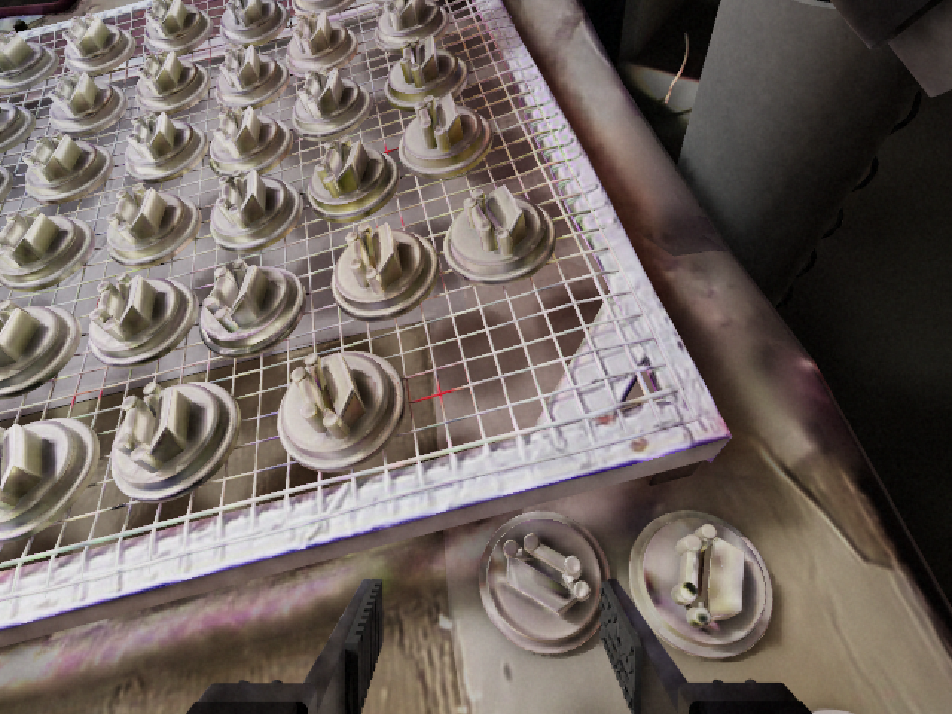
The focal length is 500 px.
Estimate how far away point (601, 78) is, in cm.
47.9
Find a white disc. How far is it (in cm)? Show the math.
Location: (371, 406)
Opposite edges: (278, 411), (406, 411)
Size in the image = 406 − 278 = 128 px
True size ≈ 6.4 cm
Distance from the camera = focal length × true size / size in the image = 500 × 6.4 / 128 = 25.0 cm
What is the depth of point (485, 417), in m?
0.313
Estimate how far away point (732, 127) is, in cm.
46.2
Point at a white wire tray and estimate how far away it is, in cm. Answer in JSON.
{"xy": [320, 524], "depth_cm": 23.0}
